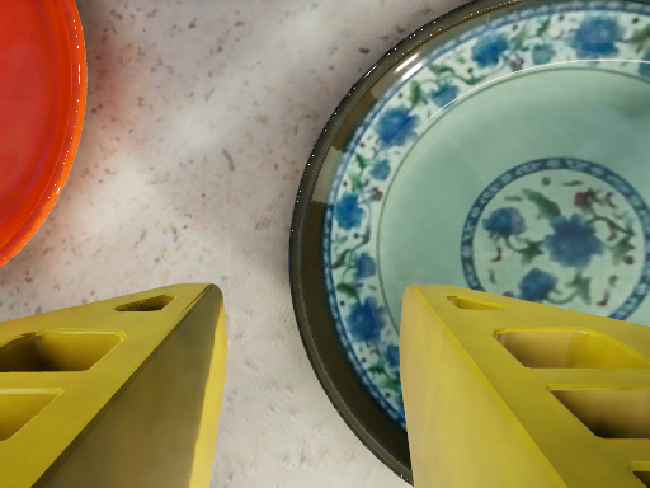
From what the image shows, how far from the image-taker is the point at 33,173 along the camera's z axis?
0.661ft

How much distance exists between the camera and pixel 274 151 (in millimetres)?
186

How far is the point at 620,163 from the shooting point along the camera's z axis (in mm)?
156

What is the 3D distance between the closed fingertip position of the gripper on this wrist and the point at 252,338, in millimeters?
113

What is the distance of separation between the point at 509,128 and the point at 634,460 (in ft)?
0.479

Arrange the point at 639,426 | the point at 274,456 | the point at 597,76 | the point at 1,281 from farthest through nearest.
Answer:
the point at 1,281, the point at 274,456, the point at 597,76, the point at 639,426

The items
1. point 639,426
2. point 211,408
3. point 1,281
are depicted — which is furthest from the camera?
point 1,281

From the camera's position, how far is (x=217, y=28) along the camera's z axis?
19.1 centimetres

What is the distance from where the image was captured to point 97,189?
20.2 cm

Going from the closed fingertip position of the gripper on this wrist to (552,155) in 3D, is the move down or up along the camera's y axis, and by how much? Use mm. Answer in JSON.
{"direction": "up", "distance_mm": 37}

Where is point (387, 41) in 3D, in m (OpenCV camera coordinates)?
(0.020, -0.065, 0.177)

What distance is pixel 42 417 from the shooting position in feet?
0.120

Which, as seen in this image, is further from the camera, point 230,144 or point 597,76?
point 230,144

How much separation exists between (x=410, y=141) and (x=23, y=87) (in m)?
0.146

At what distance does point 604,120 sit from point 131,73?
15.9 cm

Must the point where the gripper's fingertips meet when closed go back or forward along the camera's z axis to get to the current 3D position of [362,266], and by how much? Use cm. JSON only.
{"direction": "forward", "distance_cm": 9.2}

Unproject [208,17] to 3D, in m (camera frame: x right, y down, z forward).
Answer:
(-0.041, -0.079, 0.192)

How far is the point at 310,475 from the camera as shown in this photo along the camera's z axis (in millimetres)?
183

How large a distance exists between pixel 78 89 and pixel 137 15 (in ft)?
0.127

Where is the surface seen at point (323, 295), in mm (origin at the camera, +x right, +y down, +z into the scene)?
(-1, 16, 167)

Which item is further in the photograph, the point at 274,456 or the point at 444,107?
the point at 274,456

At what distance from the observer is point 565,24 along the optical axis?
0.152m

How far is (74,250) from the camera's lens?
20.5cm

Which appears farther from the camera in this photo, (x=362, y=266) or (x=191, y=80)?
(x=191, y=80)

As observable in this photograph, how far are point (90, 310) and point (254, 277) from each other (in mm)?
128

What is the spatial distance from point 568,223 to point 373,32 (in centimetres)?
8.5

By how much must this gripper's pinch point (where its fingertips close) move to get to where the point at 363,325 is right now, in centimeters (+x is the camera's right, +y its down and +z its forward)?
(1.4, 1.5, 9.0)
